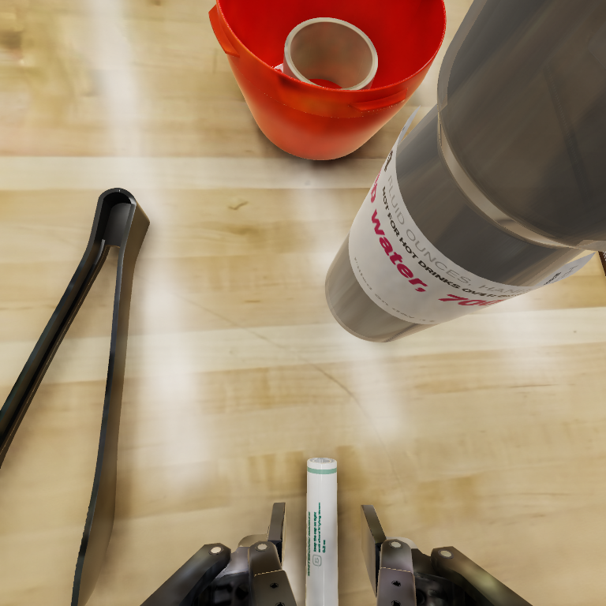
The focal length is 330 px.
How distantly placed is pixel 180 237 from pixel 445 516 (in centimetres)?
25.1

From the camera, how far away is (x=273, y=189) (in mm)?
249

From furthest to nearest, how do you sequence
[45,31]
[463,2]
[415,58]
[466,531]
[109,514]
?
1. [463,2]
2. [45,31]
3. [415,58]
4. [466,531]
5. [109,514]

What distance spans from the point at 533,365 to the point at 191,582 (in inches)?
9.60

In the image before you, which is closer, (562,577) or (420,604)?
(420,604)

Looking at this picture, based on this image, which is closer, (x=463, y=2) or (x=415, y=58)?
(x=415, y=58)

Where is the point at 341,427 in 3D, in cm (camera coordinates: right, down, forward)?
(2.5, 8.0, 21.3)

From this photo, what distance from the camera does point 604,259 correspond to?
27.2cm

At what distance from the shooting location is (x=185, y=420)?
0.20 meters

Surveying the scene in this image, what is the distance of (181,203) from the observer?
0.24 m

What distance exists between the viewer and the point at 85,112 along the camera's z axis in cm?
24.6

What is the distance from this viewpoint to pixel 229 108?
261mm

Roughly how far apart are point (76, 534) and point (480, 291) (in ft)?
0.78

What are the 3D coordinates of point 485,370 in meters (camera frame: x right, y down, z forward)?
(0.128, 0.047, 0.234)

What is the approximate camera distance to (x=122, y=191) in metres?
0.20

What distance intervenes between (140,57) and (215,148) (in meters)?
0.10

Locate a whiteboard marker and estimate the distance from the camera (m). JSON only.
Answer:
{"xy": [317, 584], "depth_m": 0.176}

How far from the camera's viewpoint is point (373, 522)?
6.26 inches
